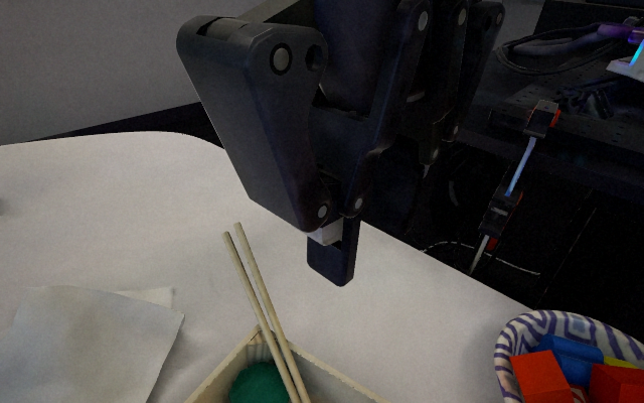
farther item, pixel (404, 51) vs the red cube seen at (537, 369) = the red cube seen at (537, 369)
estimated depth of the chopstick seen at (291, 386) = 0.23 m
closer one (pixel (357, 9), pixel (545, 340)) = pixel (357, 9)
pixel (77, 378) distance from viewpoint = 0.25 m
pixel (169, 210) observed depth = 0.46 m
larger camera distance pixel (195, 273) or pixel (89, 219) = pixel (89, 219)
3D distance between the chopstick seen at (291, 386) and the red cube seen at (537, 369) = 0.17 m
